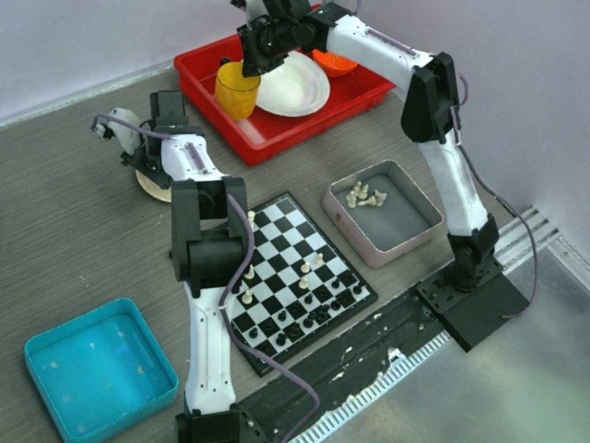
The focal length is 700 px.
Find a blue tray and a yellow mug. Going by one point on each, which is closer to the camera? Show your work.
Blue tray: at (118, 359), depth ≈ 115.4 cm
Yellow mug: at (227, 94), depth ≈ 139.2 cm
Depths: 115.4 < 139.2
Answer: blue tray
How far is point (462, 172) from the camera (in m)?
1.221
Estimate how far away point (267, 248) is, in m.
1.327
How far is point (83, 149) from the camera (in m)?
1.384
